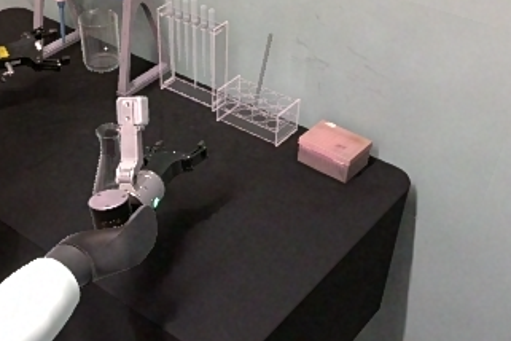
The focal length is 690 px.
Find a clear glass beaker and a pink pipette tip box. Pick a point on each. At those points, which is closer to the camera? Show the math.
Clear glass beaker: at (97, 31), depth ≈ 155.7 cm
Pink pipette tip box: at (330, 144), depth ≈ 132.4 cm
Depths: 132.4 < 155.7
Closer: pink pipette tip box
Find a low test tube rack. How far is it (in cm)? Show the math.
Position in the image: (279, 129)
Opposite edges: (216, 94), (297, 126)
Size in pixels = √((297 - 216)² + (126 - 94)²) = 87 px
Real size ≈ 18.1 cm
Distance from the camera = focal length · real size / size in pixels = 690 · 18.1 / 87 = 143.6 cm
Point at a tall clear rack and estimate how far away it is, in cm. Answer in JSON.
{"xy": [183, 90], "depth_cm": 155.4}
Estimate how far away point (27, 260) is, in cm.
128.4
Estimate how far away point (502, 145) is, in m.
1.191
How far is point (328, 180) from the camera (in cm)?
133.2
